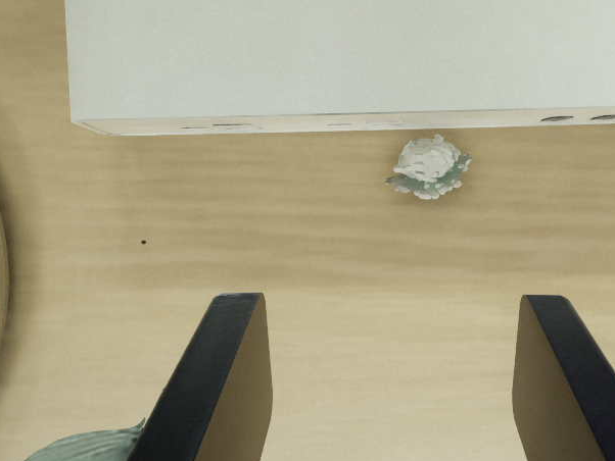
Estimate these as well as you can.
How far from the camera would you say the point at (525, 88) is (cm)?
It's about 11.6cm away.
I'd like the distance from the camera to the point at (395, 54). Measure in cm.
11.8cm.
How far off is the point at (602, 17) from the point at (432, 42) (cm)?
That's roughly 3.7cm.
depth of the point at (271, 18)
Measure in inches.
It's 4.7in away.
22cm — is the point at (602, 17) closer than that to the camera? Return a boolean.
True
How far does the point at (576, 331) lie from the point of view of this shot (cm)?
Somewhere near 7.1cm.
